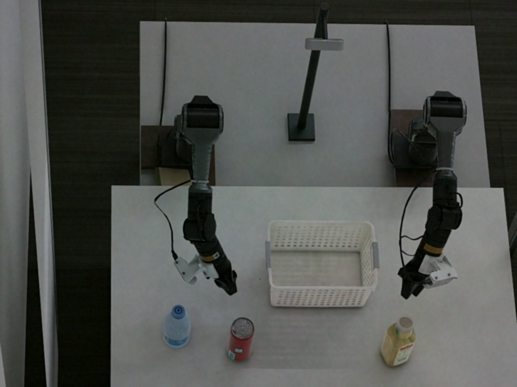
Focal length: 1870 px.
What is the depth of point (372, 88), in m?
4.960
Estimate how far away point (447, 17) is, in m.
5.911
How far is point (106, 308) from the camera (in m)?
5.369
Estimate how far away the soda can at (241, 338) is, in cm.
463.4
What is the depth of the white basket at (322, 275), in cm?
453.4
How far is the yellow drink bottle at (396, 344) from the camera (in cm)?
442.6
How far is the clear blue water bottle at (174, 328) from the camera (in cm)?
450.2
